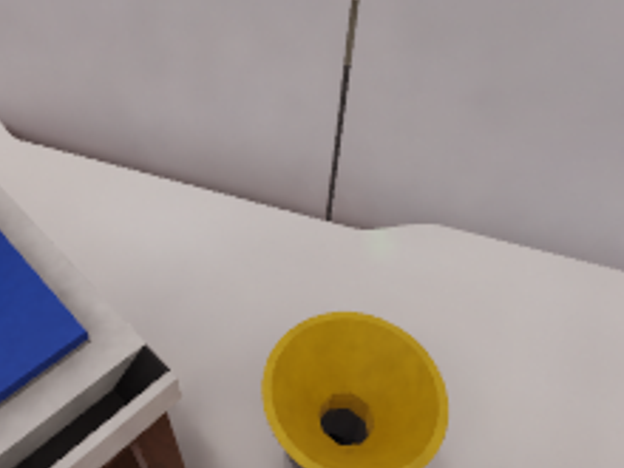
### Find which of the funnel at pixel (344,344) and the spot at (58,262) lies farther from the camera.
The funnel at pixel (344,344), it's more distant.

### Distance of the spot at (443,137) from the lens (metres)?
Looks like 0.361 metres.

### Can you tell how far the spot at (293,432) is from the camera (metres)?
It's about 0.215 metres away.

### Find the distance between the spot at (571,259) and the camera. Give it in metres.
I'd estimate 0.401 metres.

